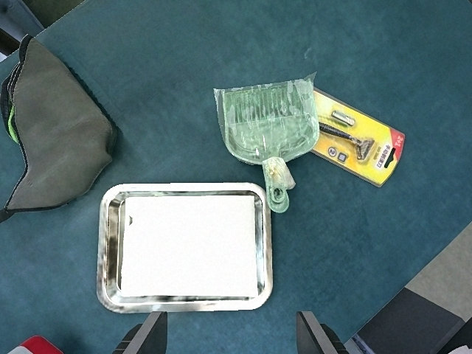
What's the spacing between the jaw tips and the gray cloth pouch?
[A] 0.117 metres [B] 0.206 metres [C] 0.364 metres
-> [C] 0.364 metres
What's the spacing between the jaw tips and the green dustpan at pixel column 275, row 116?
[A] 0.837 metres [B] 0.391 metres [C] 0.572 metres [D] 0.267 metres
-> [D] 0.267 metres
What's the spacing between the jaw tips and the yellow razor package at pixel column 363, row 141?
[A] 0.104 metres [B] 0.185 metres [C] 0.330 metres [D] 0.589 metres
-> [C] 0.330 metres
What's the spacing between the jaw tips and the steel tray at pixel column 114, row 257?
[A] 0.189 metres [B] 0.277 metres
-> [B] 0.277 metres
What's the spacing between the jaw tips and the white paper sheet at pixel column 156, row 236?
[A] 0.158 metres [B] 0.367 metres [C] 0.103 metres [D] 0.240 metres
-> [D] 0.240 metres
What's the spacing between the jaw tips and the spot at pixel column 119, row 249?
[A] 0.455 metres [B] 0.275 metres
-> [B] 0.275 metres
